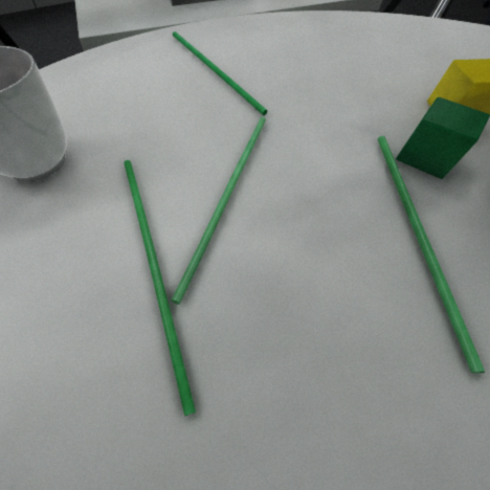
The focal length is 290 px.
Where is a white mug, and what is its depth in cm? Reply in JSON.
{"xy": [3, 112], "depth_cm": 23.0}
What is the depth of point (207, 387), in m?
0.199
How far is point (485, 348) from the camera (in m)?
0.211
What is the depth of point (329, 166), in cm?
31.1
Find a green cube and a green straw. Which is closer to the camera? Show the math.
Green cube: at (440, 145), depth ≈ 27.8 cm
Green straw: at (470, 360), depth ≈ 20.1 cm
Comparison: 20.1 < 27.8
Closer: green straw
